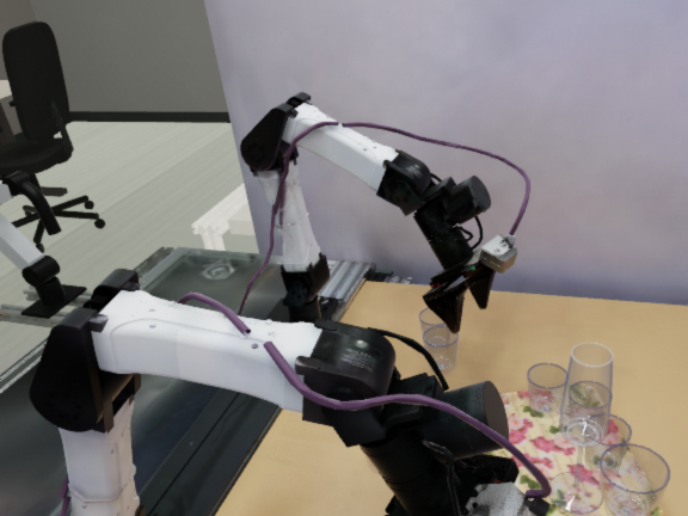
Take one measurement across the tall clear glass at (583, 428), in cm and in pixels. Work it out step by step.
Real size ≈ 5.9 cm
Edges: (559, 426), (607, 430)
Size in pixels = sqrt((607 - 559)^2 + (430 - 426)^2) = 48 px
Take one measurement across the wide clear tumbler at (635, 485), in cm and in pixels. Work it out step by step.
Real size ≈ 8.1 cm
Edges: (599, 485), (667, 485)
Size in pixels = 667 - 599 = 68 px
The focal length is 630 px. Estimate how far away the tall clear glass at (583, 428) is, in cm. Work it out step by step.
Depth = focal length * real size / size in pixels = 630 * 5.9 / 48 = 77.4 cm
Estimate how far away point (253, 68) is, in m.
1.327
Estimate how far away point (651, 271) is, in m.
1.295
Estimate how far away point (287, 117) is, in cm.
99.8
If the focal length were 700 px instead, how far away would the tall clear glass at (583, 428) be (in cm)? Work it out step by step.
Depth = focal length * real size / size in pixels = 700 * 5.9 / 48 = 86.0 cm
